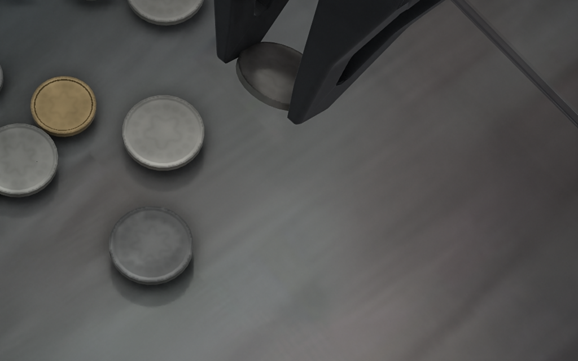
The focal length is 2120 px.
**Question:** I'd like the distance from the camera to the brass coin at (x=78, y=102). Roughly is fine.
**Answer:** Around 65 centimetres.

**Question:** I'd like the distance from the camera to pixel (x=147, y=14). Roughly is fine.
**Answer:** Around 66 centimetres.

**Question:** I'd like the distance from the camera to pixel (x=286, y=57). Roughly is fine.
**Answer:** Around 56 centimetres.

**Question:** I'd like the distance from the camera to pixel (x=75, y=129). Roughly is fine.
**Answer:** Around 64 centimetres.

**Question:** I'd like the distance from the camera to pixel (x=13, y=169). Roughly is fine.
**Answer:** Around 64 centimetres.

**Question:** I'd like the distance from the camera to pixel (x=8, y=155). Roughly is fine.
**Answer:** Around 64 centimetres.

